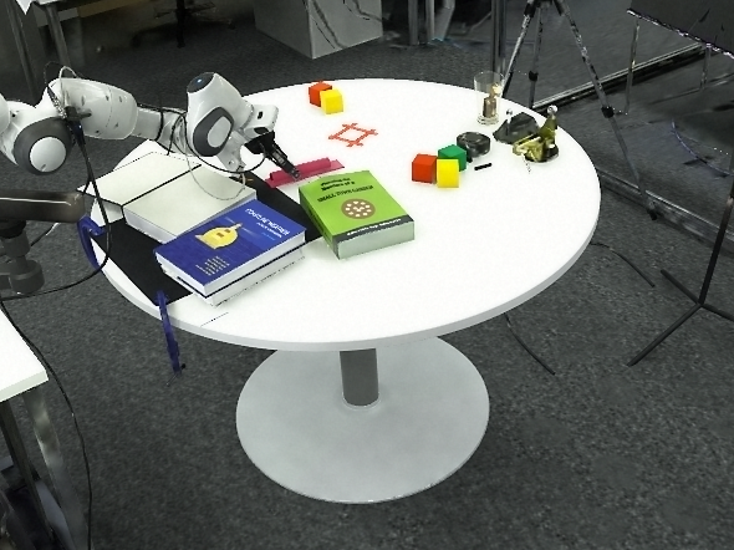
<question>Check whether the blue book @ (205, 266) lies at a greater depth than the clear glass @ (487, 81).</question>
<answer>no</answer>
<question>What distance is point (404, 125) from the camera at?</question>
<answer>2.45 metres</answer>
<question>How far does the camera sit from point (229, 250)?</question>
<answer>1.87 metres</answer>
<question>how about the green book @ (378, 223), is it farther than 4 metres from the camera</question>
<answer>no</answer>
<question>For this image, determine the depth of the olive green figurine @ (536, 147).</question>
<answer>2.24 metres</answer>
